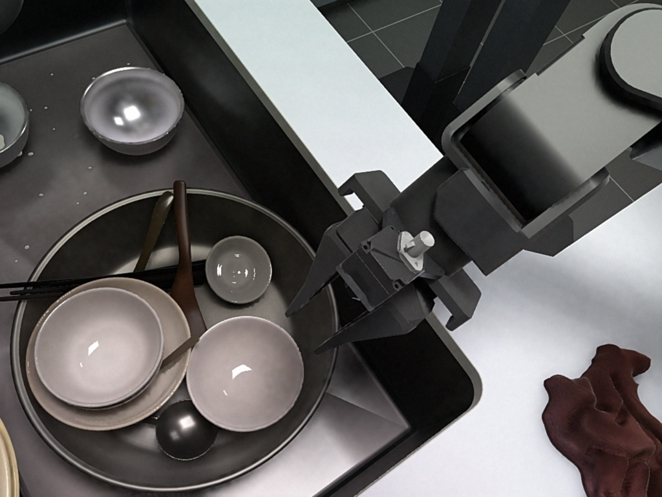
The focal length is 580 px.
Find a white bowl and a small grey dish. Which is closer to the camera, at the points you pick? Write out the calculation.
White bowl: pixel (80, 358), depth ≈ 56.9 cm
Small grey dish: pixel (245, 270), depth ≈ 65.6 cm
Comparison: 56.9 < 65.6
Answer: white bowl
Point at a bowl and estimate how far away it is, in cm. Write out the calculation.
Location: (147, 101)
Opposite edges: (87, 86), (176, 130)
Apparent size = √((176 − 87)² + (130 − 86)²) = 99 px
Physical size ≈ 12.3 cm
Distance = focal length × physical size / apparent size = 580 × 12.3 / 99 = 72.1 cm
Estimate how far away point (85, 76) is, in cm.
76.3
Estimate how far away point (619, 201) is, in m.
1.652
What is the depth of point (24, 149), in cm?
70.0
